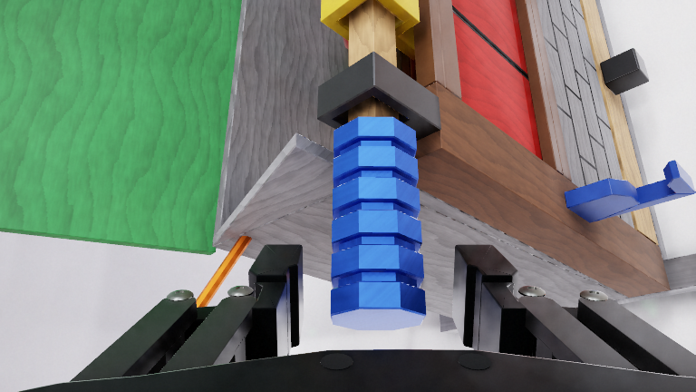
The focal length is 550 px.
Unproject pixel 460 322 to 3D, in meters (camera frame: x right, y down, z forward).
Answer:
(0.023, 0.026, 0.113)

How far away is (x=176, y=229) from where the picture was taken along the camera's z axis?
0.642ft

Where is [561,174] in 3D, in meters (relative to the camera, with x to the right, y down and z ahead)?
(0.073, -0.007, 0.189)

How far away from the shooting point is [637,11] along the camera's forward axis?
0.309 m

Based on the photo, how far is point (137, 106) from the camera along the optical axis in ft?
0.692

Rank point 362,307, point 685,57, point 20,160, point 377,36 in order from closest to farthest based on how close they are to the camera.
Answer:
point 362,307, point 377,36, point 20,160, point 685,57

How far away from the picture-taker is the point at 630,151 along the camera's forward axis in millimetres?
267

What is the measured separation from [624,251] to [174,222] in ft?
0.560

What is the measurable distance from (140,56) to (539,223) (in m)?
0.164

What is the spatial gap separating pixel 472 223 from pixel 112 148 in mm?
131

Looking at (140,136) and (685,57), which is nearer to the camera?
(140,136)

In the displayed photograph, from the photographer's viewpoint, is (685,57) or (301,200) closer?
(301,200)

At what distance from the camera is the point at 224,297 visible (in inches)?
18.35

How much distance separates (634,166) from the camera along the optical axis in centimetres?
26.5

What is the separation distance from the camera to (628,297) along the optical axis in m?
0.254

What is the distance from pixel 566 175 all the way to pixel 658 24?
0.164m

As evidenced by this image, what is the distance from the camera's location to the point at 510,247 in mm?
196
